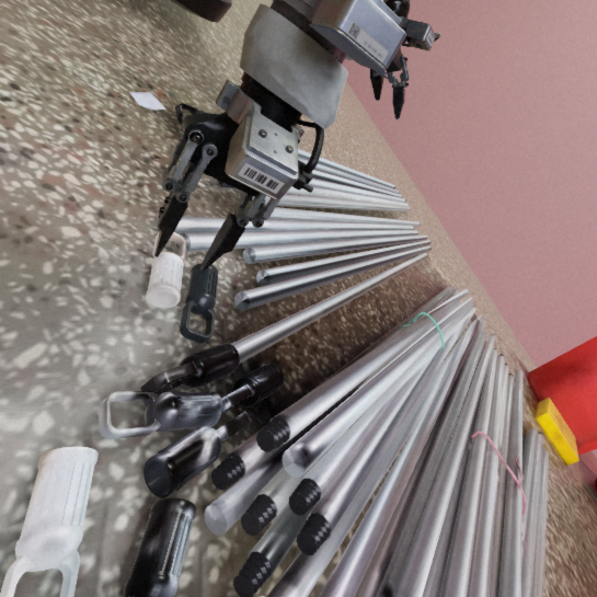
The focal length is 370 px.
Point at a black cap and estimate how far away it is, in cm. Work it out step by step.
Position in the image: (176, 406)
Endpoints: (158, 394), (162, 432)
Size in the image = sqrt((162 - 158)^2 + (432 - 394)^2) = 38 px
Actual size: about 2.6 cm
Distance from the camera = focal length * actual size / size in the image = 370 * 2.6 / 38 = 25.3 cm
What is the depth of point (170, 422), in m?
0.264
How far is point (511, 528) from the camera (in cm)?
46.4
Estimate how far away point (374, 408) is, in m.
0.416
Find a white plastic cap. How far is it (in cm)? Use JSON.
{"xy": [163, 276], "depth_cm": 33.3}
